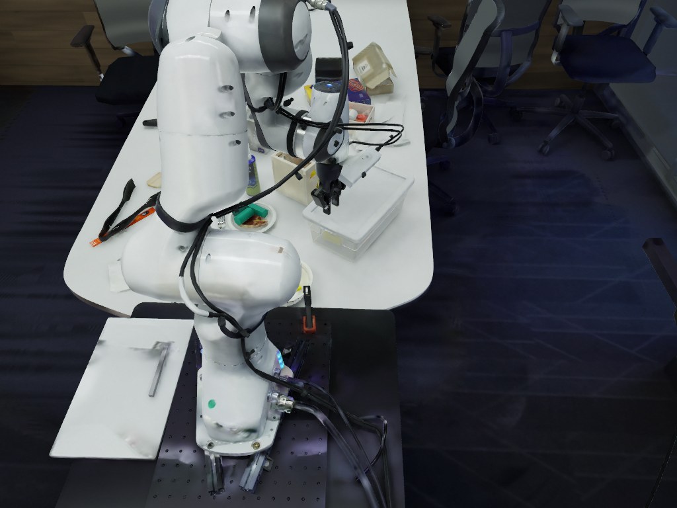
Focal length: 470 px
1. Depth comparison between the chair located at [496, 12] and the white rectangular slab located at [116, 383]: which is farther?
the chair
2. Estimate how far from the lens the spot at pixel [1, 331] is. Answer in feet. Roughly is fine.
7 ft
3. Who's farther from the camera here, the spot at pixel [377, 303] or the spot at pixel [187, 239]?
the spot at pixel [377, 303]
4. How far from the camera would you say the spot at pixel [360, 238] is (feet)? Roughly is fine.
4 ft
